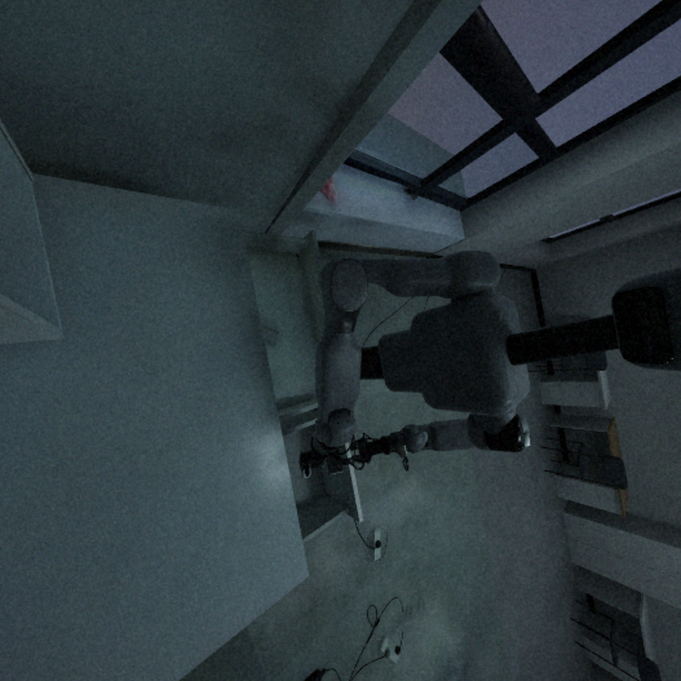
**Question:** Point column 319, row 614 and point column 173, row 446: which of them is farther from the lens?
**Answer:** point column 319, row 614

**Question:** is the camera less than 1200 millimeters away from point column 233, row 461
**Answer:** yes

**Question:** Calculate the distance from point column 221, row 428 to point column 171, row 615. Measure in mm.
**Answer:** 365 millimeters

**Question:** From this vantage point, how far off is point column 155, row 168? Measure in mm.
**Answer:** 878 millimeters

